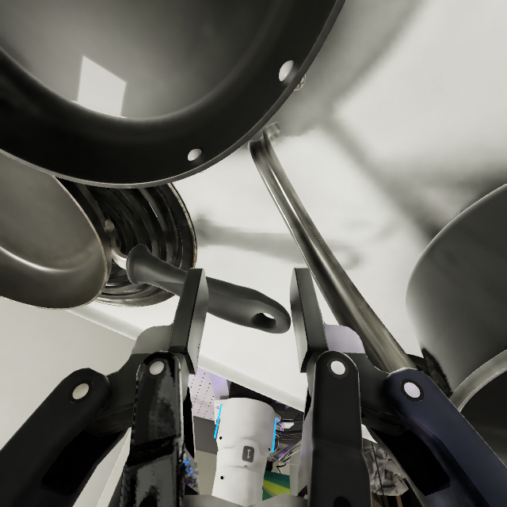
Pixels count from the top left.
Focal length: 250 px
(1) How far should you strafe to line up with the point at (418, 173)?
a: 126 mm to the left
b: 126 mm to the right
Solution: b
(2) Camera view: the point at (176, 52) left or right of the gripper?
a: left
b: right
Solution: a
(3) In this picture, the point at (382, 87) is left of the gripper or right?
a: left
b: right
Solution: b
(4) What distance along the pointing axis separates the jaws from the point at (418, 173)?
a: 175 mm
b: 105 mm
c: 489 mm
d: 293 mm
Solution: b
(5) Give me the depth of the point at (382, 87).
a: 53 mm
b: 288 mm
c: 164 mm
d: 94 mm
Solution: c
